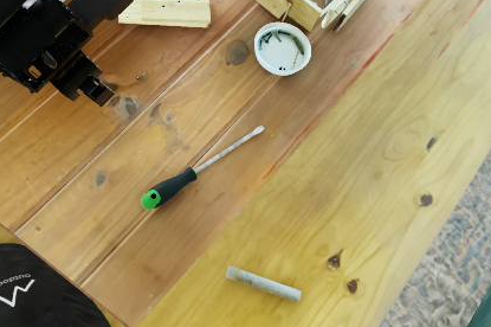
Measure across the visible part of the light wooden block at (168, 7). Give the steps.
Real size ≈ 11.8 cm
Edge pixels: (141, 6), (209, 9)
Size in pixels = √((209 − 141)² + (9 − 6)²) = 68 px
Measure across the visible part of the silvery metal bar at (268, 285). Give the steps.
Real size ≈ 13.6 cm
Edge pixels: (227, 271), (300, 297)
Size in pixels = √((300 − 227)² + (297 − 271)²) = 77 px
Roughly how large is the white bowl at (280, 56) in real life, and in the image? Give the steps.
Real size ≈ 10.0 cm
Edge pixels: (254, 49), (310, 49)
Size in pixels = 310 − 254 = 56 px
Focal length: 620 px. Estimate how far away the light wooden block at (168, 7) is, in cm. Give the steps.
Depth = focal length × real size / size in pixels = 620 × 11.8 / 68 = 107.6 cm
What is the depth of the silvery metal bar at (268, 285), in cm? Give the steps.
Depth = focal length × real size / size in pixels = 620 × 13.6 / 77 = 109.5 cm
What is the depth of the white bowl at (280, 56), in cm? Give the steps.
Depth = focal length × real size / size in pixels = 620 × 10.0 / 56 = 110.7 cm
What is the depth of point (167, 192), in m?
0.92
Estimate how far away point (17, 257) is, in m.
1.00
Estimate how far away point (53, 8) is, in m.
0.66
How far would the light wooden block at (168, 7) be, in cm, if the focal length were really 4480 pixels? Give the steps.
Depth = focal length × real size / size in pixels = 4480 × 11.8 / 68 = 777.4 cm
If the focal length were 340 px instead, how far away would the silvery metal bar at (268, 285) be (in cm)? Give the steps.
Depth = focal length × real size / size in pixels = 340 × 13.6 / 77 = 60.1 cm
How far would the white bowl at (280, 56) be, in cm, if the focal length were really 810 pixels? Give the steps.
Depth = focal length × real size / size in pixels = 810 × 10.0 / 56 = 144.6 cm
